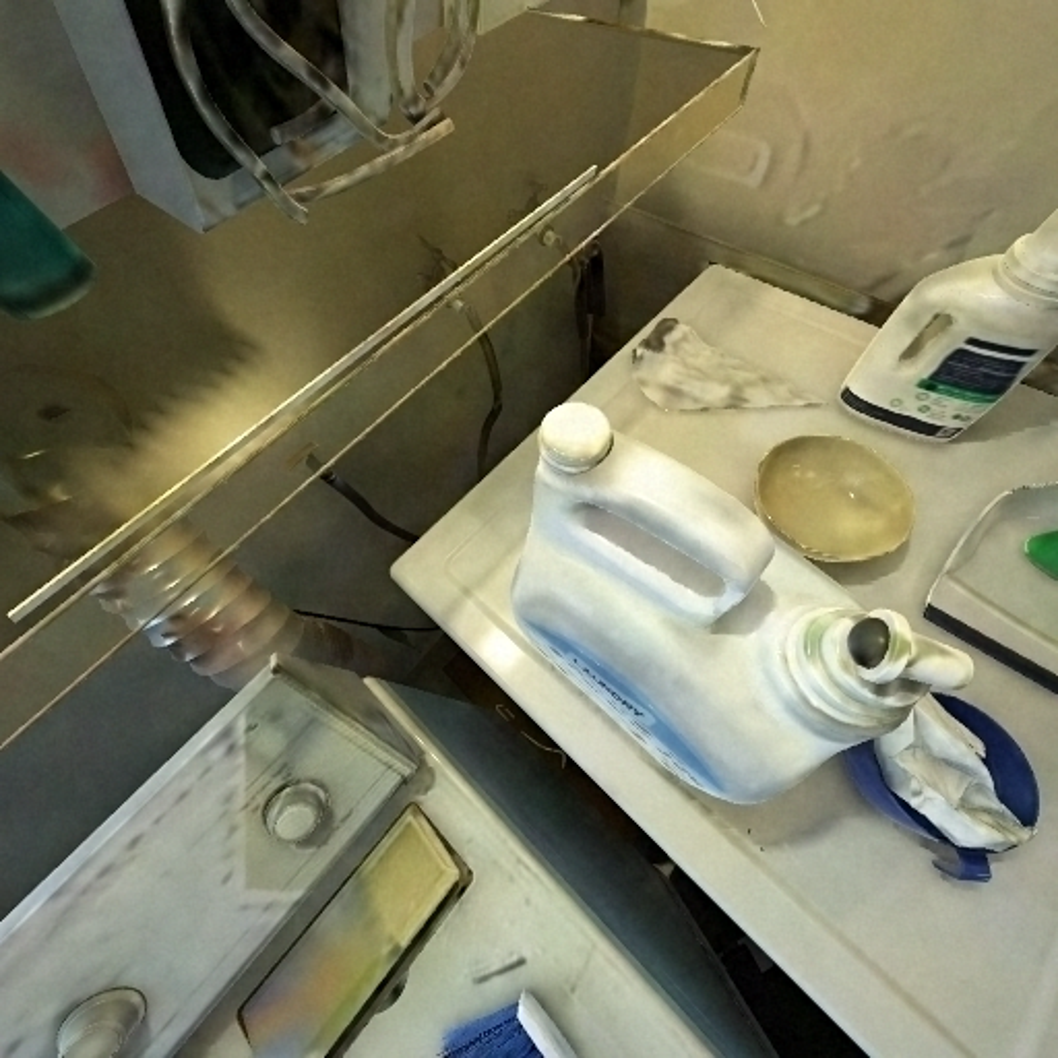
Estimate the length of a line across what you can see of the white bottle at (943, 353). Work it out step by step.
Actual size ≈ 14.1 cm
Opposite edges: (898, 308), (994, 404)
Apparent size = √((994 − 898)² + (404 − 308)²) = 136 px
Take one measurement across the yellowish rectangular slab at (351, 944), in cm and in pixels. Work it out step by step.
Actual size ≈ 8.7 cm
Opposite edges: (318, 917), (386, 973)
Apparent size = √((386 − 318)² + (973 − 917)²) = 88 px
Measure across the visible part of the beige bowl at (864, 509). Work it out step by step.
Actual size ≈ 14.8 cm
Opposite edges: (754, 498), (912, 498)
Apparent size = 912 − 754 = 158 px
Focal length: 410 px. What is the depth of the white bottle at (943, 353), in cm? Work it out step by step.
Distance = focal length × actual size / apparent size = 410 × 14.1 / 136 = 42.5 cm
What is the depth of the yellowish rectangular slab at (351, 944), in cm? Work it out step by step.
Distance = focal length × actual size / apparent size = 410 × 8.7 / 88 = 40.5 cm
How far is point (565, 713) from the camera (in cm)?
39.1
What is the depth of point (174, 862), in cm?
32.8
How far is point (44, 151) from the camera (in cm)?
29.9
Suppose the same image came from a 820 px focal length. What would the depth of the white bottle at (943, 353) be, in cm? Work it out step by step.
Distance = focal length × actual size / apparent size = 820 × 14.1 / 136 = 85.0 cm
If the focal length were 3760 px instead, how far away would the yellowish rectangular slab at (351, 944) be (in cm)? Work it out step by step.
Distance = focal length × actual size / apparent size = 3760 × 8.7 / 88 = 371.7 cm
